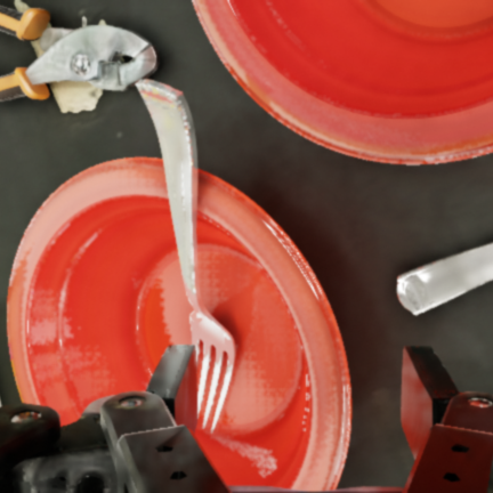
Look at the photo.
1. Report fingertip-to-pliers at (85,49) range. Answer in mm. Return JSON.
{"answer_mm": 221}
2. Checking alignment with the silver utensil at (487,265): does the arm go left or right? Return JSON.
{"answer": "right"}
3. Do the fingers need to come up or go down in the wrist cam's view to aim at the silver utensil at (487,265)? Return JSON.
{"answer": "up"}
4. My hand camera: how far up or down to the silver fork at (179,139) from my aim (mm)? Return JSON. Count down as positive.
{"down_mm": -58}
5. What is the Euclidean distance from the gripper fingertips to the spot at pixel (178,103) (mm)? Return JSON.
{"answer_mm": 102}
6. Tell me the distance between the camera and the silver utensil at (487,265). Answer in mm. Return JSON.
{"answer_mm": 273}
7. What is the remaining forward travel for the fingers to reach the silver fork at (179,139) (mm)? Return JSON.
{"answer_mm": 76}
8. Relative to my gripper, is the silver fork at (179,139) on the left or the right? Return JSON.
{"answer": "left"}
